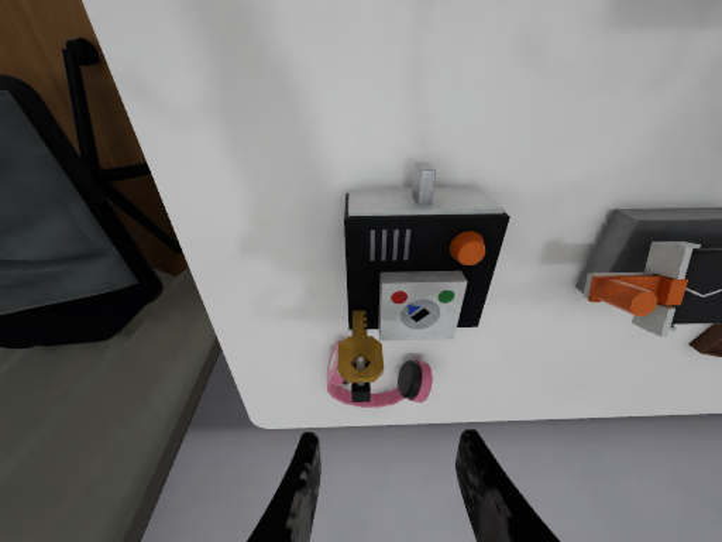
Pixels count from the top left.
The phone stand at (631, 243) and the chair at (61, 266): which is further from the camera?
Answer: chair
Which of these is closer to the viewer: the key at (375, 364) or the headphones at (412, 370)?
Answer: key
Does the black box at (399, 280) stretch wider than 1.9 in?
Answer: Yes
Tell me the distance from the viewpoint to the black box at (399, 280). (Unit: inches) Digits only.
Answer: 7.9
